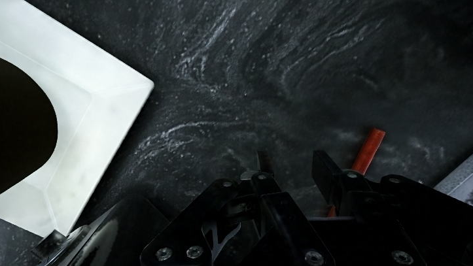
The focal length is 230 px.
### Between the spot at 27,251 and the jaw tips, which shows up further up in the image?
the jaw tips

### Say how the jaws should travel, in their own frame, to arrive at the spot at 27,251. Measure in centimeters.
left: 26.0 cm, then down: 12.2 cm, then forward: 3.3 cm

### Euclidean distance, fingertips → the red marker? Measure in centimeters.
about 9.3 cm

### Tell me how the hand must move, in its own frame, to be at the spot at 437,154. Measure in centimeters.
right: 16.0 cm, then down: 1.9 cm, then forward: 6.1 cm

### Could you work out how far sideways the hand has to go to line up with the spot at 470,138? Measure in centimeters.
right: 18.8 cm

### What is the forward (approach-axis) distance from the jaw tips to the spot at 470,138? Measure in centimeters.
about 6.3 cm

